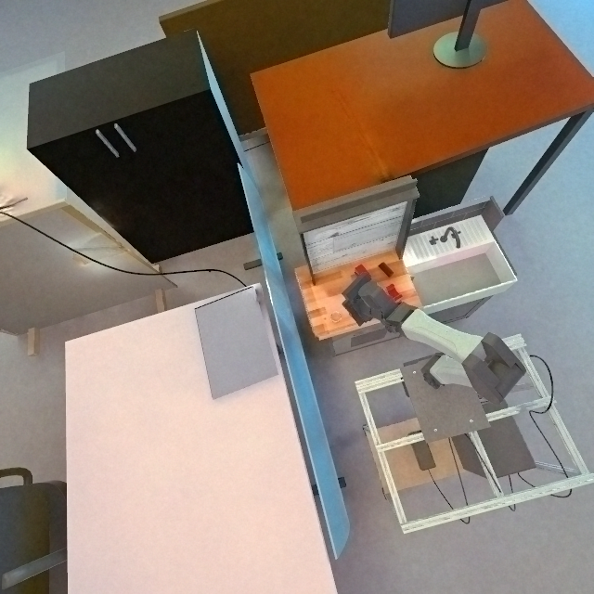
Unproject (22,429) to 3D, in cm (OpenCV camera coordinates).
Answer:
(-146.4, 70.6, 182.9)

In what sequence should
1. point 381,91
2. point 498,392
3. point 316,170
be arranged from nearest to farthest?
1. point 498,392
2. point 316,170
3. point 381,91

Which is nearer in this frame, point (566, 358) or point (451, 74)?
point (451, 74)

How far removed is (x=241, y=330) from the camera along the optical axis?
1083 mm

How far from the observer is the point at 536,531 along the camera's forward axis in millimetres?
1380

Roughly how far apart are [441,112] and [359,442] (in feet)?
4.625

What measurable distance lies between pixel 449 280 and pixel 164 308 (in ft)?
4.803

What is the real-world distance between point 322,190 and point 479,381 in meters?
0.816

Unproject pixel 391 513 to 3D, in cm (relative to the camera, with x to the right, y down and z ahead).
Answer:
(40.4, 93.0, 146.9)

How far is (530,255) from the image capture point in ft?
5.791

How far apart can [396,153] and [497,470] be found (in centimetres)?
112.0

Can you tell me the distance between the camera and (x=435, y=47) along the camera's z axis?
1.370 m

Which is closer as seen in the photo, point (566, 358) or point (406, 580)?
point (406, 580)

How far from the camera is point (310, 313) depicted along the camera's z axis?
49.56 inches

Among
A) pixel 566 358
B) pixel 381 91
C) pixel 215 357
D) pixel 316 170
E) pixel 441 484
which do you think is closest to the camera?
pixel 215 357

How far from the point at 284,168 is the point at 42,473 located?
190.9 centimetres

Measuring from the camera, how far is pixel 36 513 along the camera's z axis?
107.3 cm

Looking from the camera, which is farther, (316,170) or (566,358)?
(566,358)

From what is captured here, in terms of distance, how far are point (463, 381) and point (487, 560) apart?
3.516ft

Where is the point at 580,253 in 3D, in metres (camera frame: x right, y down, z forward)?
(1.435, -0.218, 1.733)

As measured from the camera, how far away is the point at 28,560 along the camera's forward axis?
1001 millimetres

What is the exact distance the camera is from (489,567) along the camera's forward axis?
4.469 ft

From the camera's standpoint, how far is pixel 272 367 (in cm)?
103.1
